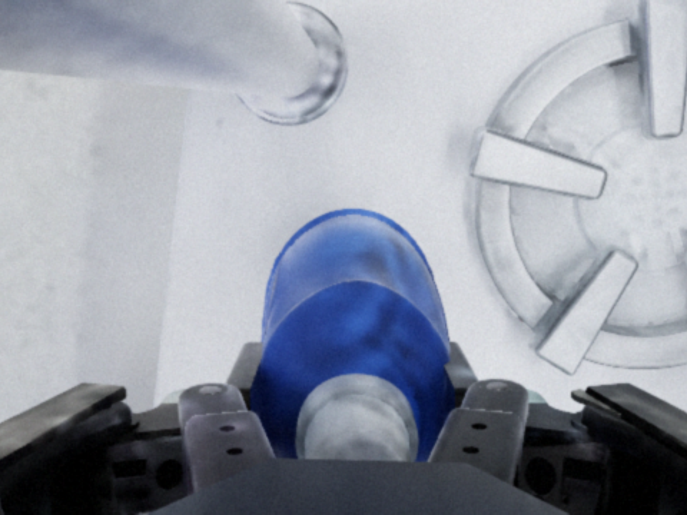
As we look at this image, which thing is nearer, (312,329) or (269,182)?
(312,329)

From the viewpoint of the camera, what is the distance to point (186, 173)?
0.31 m

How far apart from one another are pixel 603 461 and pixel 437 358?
0.04 metres

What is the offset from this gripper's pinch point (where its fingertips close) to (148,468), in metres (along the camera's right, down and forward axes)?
(-0.038, 0.007, -0.055)

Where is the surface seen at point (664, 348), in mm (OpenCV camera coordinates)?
(121, 34, 309)

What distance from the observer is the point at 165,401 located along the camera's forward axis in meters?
0.17

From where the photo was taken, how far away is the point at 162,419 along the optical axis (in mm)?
155

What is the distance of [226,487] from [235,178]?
0.822 feet

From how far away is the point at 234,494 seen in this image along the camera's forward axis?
0.218 ft

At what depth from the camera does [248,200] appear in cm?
31.3

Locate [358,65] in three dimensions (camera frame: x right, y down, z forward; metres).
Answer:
(0.006, -0.072, 0.304)

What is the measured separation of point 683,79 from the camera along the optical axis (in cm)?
27.9

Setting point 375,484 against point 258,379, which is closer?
point 375,484

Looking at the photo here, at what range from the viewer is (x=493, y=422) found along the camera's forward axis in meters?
0.13

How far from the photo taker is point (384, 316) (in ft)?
0.57

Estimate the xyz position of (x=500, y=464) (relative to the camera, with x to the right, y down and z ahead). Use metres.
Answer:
(0.022, 0.029, 0.114)

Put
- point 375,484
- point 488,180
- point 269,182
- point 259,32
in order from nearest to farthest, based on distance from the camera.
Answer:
point 375,484 → point 259,32 → point 488,180 → point 269,182

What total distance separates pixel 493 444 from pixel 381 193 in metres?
0.20

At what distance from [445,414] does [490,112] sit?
0.16 meters

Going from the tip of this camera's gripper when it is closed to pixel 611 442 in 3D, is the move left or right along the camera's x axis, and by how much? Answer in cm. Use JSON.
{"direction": "right", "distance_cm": 4.5}

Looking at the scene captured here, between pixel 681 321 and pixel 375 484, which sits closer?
pixel 375 484

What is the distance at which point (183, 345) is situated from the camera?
323 millimetres

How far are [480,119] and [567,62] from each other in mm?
37

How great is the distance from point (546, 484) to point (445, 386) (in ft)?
0.11

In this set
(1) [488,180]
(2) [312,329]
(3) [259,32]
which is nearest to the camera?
(3) [259,32]

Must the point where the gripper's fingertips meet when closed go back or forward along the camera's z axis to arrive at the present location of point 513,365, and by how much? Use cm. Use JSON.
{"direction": "forward", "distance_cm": 11.9}

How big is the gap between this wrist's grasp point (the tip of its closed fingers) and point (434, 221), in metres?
0.12
